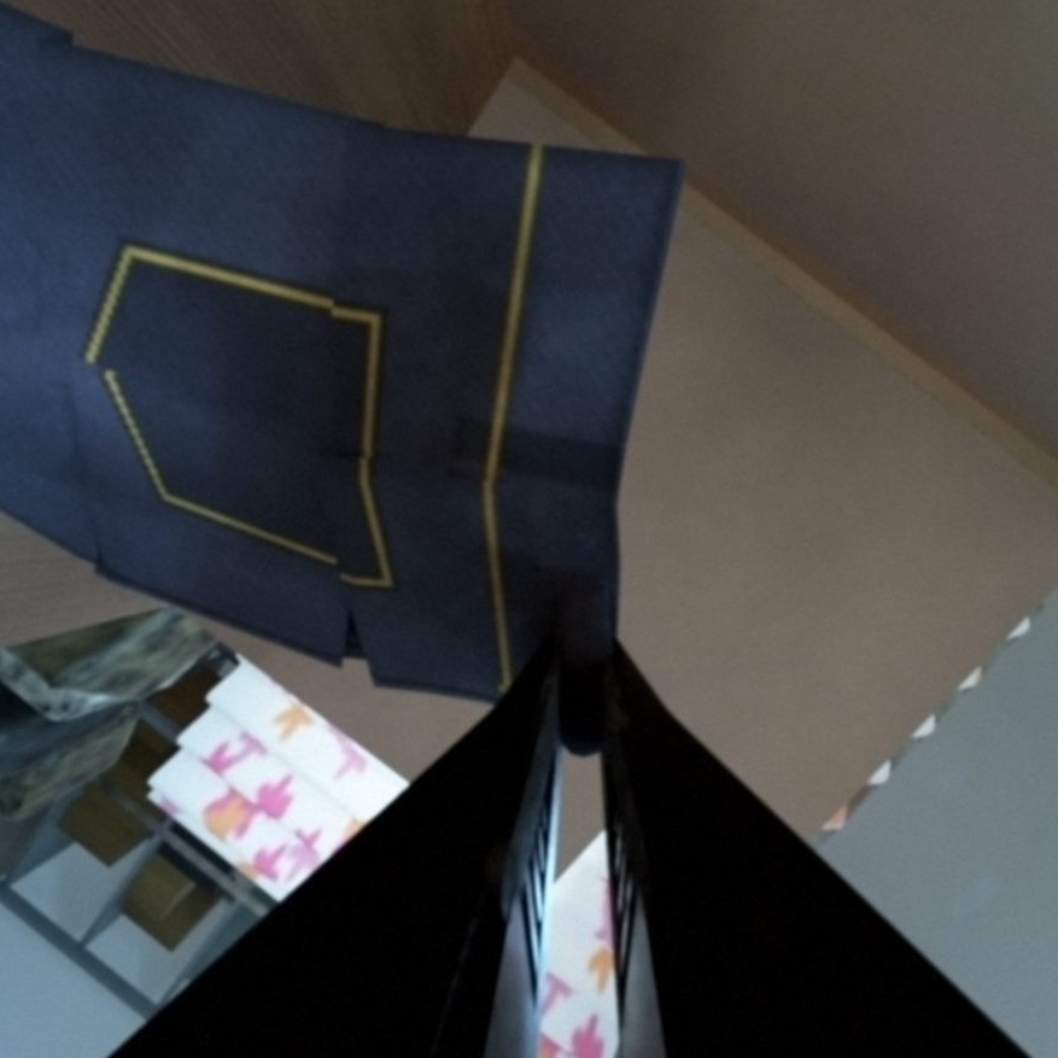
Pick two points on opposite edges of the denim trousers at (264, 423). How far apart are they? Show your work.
Actual span ≈ 14.5 cm
Edges: (216, 622), (340, 113)
Apparent span = √((340 - 216)² + (622 - 113)²) = 524 px
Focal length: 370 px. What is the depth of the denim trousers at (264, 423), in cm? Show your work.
Distance from the camera = focal length · actual span / apparent span = 370 · 14.5 / 524 = 10.2 cm
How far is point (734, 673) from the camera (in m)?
0.425
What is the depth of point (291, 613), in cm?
11.7
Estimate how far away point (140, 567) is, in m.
0.118
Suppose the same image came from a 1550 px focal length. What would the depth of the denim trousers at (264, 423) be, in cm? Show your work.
Distance from the camera = focal length · actual span / apparent span = 1550 · 14.5 / 524 = 42.9 cm
